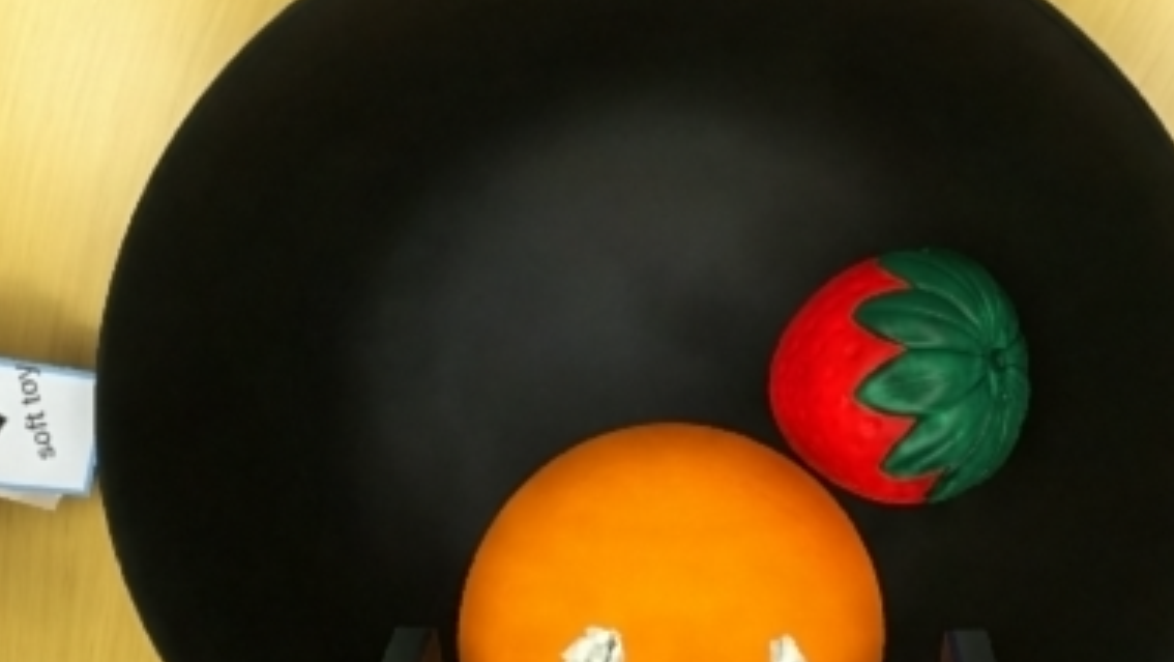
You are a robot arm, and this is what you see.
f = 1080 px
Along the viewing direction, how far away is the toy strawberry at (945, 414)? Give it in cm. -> Looks like 15.9 cm.
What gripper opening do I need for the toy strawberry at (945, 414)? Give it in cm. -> The toy strawberry at (945, 414): about 4.1 cm.
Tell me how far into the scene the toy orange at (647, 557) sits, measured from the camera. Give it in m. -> About 0.158 m.
